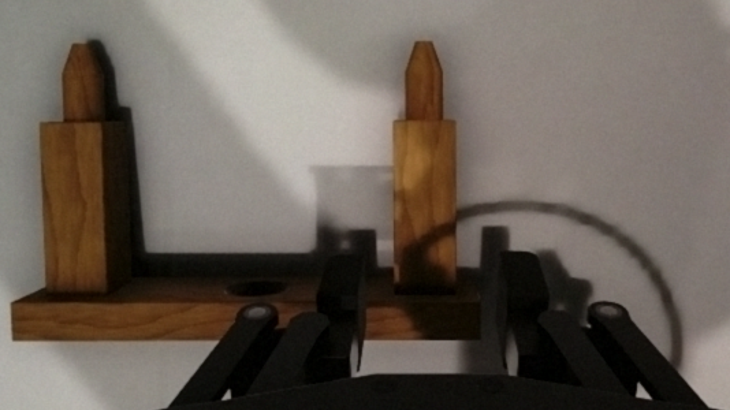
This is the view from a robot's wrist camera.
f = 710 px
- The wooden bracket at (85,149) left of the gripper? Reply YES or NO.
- YES
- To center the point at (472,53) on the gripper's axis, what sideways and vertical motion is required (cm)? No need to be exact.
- right: 1 cm, up: 4 cm
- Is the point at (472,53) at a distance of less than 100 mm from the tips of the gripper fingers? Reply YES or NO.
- YES
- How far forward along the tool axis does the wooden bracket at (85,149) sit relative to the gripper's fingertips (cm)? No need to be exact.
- about 3 cm
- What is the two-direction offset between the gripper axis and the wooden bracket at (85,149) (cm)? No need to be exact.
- left: 9 cm, up: 2 cm
